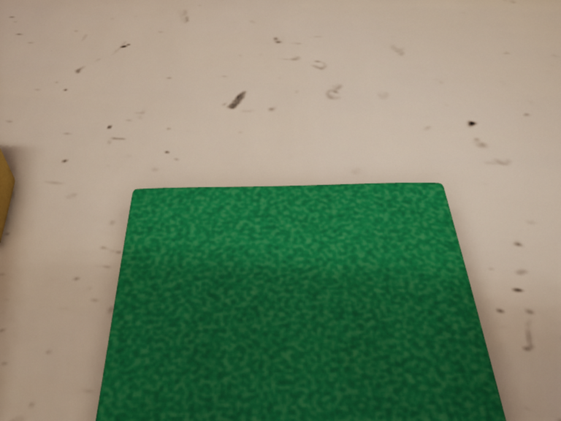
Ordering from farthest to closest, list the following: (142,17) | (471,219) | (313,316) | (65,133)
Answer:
(142,17) → (65,133) → (471,219) → (313,316)

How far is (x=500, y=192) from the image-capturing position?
166 millimetres

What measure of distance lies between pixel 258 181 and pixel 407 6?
0.095 metres

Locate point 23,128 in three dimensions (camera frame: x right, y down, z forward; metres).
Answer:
(-0.073, -0.023, 0.182)

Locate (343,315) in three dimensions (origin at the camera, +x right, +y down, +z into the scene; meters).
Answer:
(0.011, 0.019, 0.117)

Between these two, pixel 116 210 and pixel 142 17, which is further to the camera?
pixel 142 17

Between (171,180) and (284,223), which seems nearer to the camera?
(284,223)

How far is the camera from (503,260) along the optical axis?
0.152 m

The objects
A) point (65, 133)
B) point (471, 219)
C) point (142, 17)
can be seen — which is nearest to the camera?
point (471, 219)

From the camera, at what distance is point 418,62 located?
0.201 meters

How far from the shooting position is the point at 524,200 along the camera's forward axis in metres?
0.164

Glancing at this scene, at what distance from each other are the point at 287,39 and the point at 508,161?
0.265 ft

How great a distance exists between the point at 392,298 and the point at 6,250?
0.094 meters

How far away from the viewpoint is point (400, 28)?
212mm

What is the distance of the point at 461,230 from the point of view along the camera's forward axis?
0.158 m

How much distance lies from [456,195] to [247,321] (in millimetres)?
74

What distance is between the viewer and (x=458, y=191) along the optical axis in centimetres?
16.6

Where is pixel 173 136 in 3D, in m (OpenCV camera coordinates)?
(-0.030, -0.021, 0.180)

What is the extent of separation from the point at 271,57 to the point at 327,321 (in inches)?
4.37

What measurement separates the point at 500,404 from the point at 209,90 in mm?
124

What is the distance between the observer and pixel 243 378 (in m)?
0.110

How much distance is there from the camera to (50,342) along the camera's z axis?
0.454 feet

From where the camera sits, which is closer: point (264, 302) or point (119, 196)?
point (264, 302)
